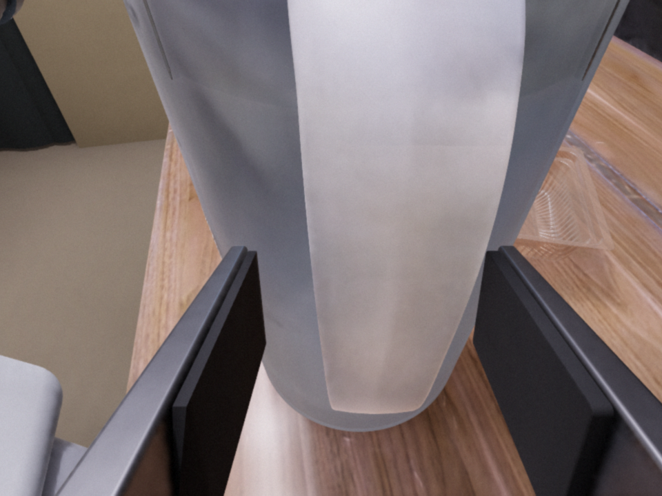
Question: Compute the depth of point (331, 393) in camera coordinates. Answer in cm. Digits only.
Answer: 11.5

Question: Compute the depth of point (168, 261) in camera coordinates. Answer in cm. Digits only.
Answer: 37.1

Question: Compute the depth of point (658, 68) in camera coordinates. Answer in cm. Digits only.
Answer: 62.9

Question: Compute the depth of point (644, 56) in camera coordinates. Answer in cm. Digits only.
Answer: 66.1

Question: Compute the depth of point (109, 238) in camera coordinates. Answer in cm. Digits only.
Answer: 167.0

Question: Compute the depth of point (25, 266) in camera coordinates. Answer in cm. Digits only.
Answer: 158.0

